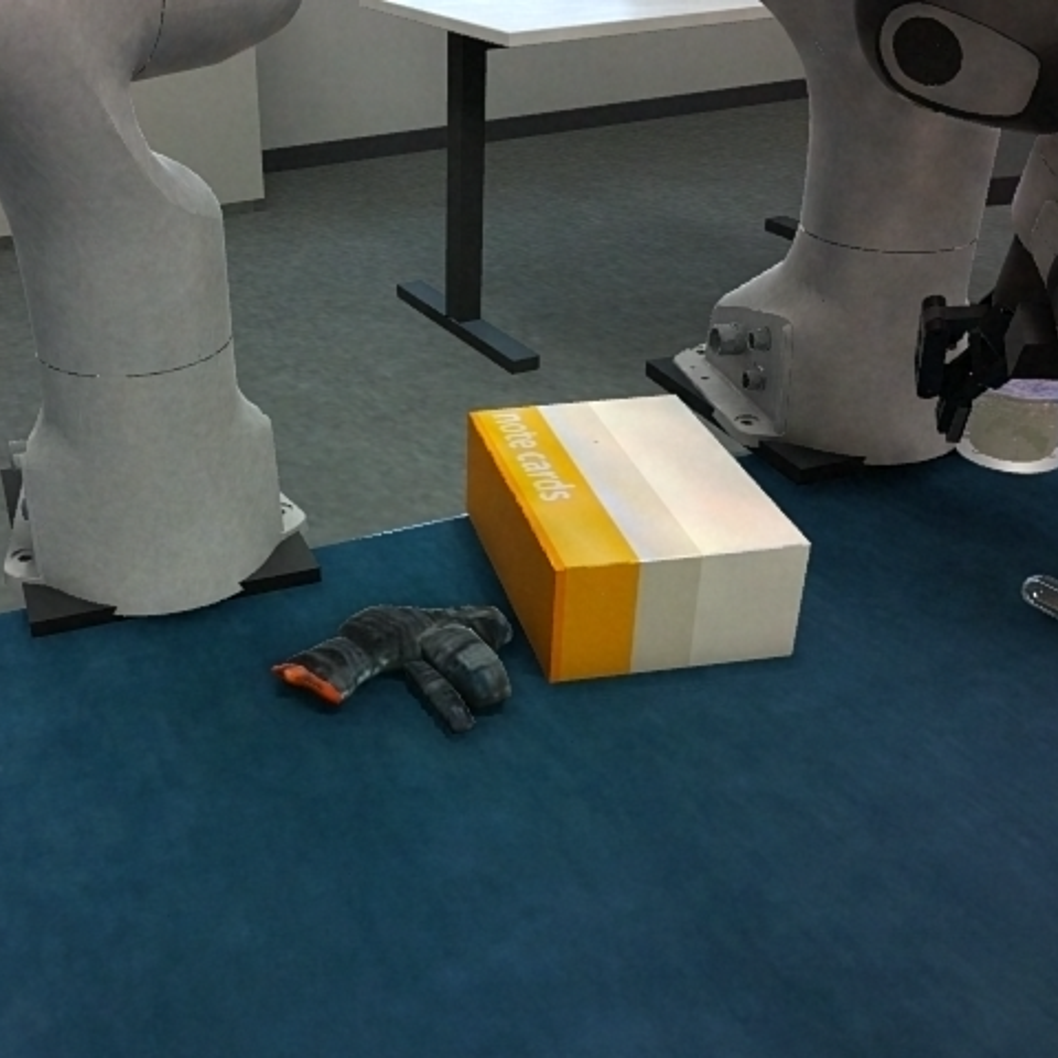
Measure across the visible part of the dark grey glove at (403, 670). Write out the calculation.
Real size ≈ 12.0 cm
Edge pixels: (271, 670), (504, 670)
Apparent size = 504 - 271 = 233 px
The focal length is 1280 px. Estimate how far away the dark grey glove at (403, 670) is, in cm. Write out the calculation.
Depth = focal length × real size / apparent size = 1280 × 12.0 / 233 = 65.9 cm
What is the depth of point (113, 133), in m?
0.604
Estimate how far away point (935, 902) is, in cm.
53.2
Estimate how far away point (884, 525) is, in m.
0.803
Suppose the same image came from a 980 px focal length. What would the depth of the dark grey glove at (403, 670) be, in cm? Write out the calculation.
Depth = focal length × real size / apparent size = 980 × 12.0 / 233 = 50.5 cm
